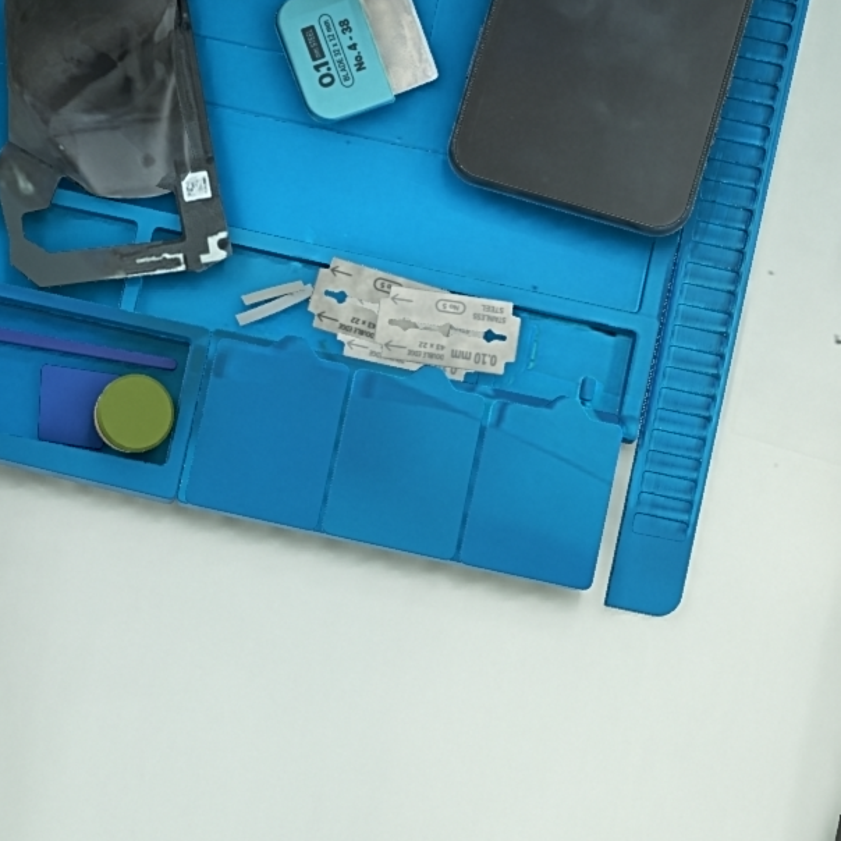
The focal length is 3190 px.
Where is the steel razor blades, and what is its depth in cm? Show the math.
Pixel: (371, 291)
Endpoints: (366, 340), (387, 273)
Size in the image = sqrt((387 - 366)^2 + (340 - 273)^2) = 70 px
Physical size ≈ 2.1 cm
Depth = focal length * physical size / size in the image = 3190 * 2.1 / 70 = 95.7 cm
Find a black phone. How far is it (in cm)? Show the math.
Pixel: (609, 114)
Endpoints: (480, 29), (726, 99)
Size in the image = sqrt((726 - 480)^2 + (99 - 29)^2) = 256 px
Physical size ≈ 7.6 cm
Depth = focal length * physical size / size in the image = 3190 * 7.6 / 256 = 94.7 cm
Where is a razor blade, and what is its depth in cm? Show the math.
Pixel: (429, 302)
Endpoints: (376, 319), (517, 340)
Size in the image = sqrt((517 - 376)^2 + (340 - 319)^2) = 143 px
Physical size ≈ 4.3 cm
Depth = focal length * physical size / size in the image = 3190 * 4.3 / 143 = 95.9 cm
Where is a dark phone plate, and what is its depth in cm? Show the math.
Pixel: (130, 36)
Endpoints: (8, 128), (202, 93)
Size in the image = sqrt((202 - 8)^2 + (128 - 93)^2) = 197 px
Physical size ≈ 6.0 cm
Depth = focal length * physical size / size in the image = 3190 * 6.0 / 197 = 97.2 cm
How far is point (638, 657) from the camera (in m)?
0.962
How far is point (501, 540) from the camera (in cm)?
94.9
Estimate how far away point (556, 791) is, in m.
0.959
